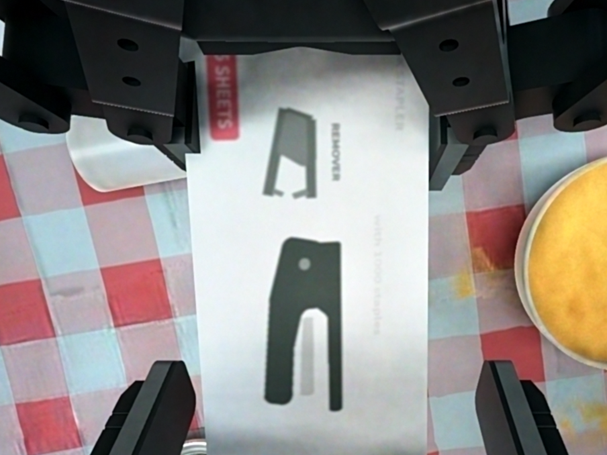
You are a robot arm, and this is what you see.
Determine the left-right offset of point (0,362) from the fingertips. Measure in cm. 23 cm left.
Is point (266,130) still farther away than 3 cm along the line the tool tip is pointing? No.
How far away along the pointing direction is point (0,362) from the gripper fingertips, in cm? 11 cm.
